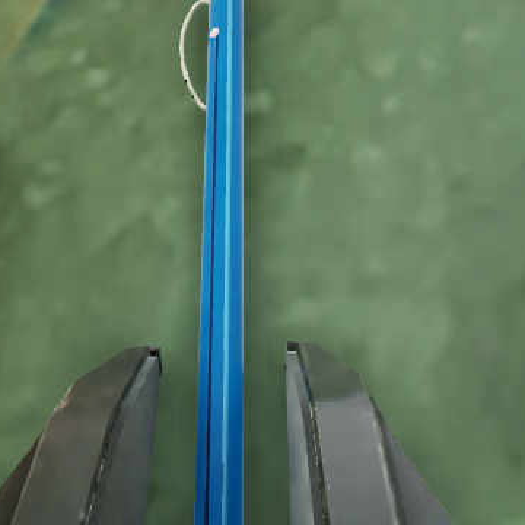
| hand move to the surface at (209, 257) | Left by 4 mm / up by 12 mm / forward by 10 mm. |
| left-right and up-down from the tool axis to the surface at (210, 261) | Left by 3 mm / up by 12 mm. |
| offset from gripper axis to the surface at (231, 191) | Left by 0 mm / up by 19 mm. |
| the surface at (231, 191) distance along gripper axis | 20 mm. |
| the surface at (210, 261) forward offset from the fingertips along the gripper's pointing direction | 9 mm. |
